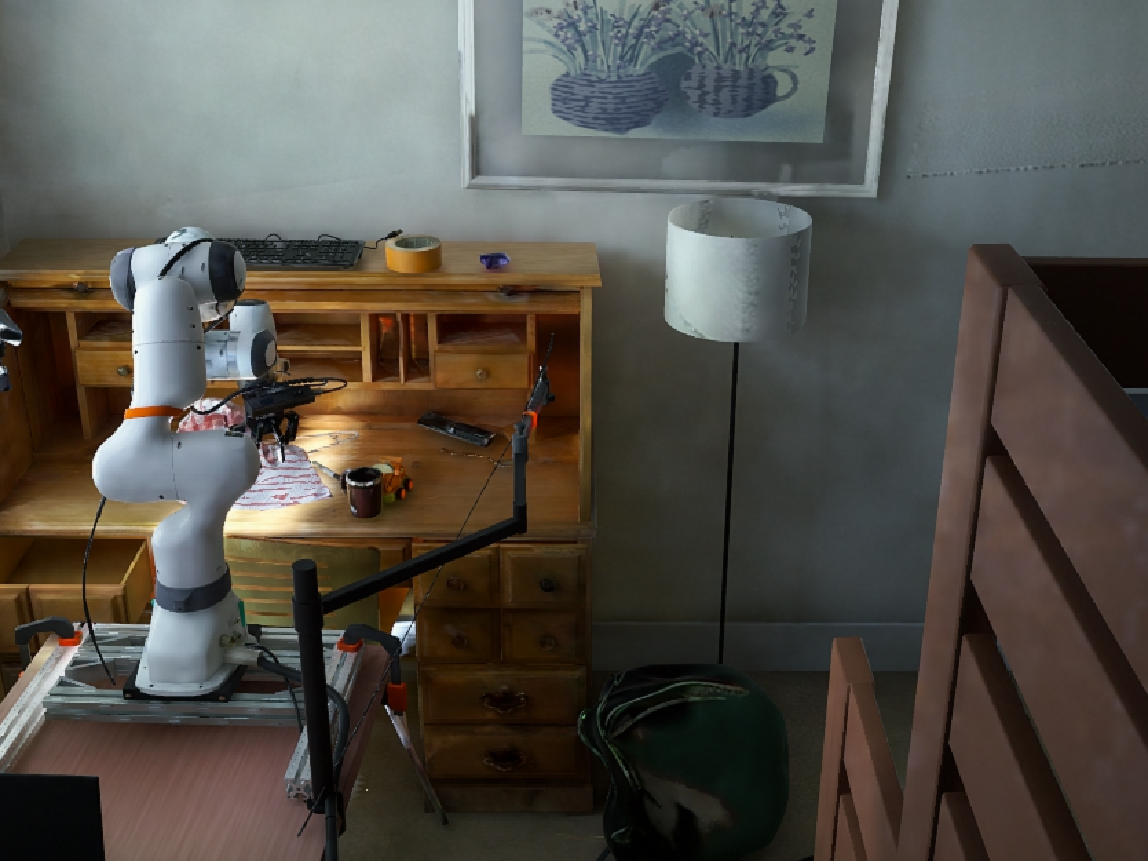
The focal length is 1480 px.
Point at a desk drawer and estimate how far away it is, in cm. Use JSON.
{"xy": [521, 708], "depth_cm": 317.6}
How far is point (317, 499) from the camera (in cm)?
306.5
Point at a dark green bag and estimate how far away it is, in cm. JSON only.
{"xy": [672, 741], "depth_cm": 300.8}
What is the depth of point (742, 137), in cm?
323.2
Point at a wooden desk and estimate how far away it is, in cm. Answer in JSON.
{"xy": [362, 299], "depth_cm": 309.4}
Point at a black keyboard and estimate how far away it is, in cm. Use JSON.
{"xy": [258, 251], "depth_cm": 314.1}
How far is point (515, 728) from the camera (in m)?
3.205
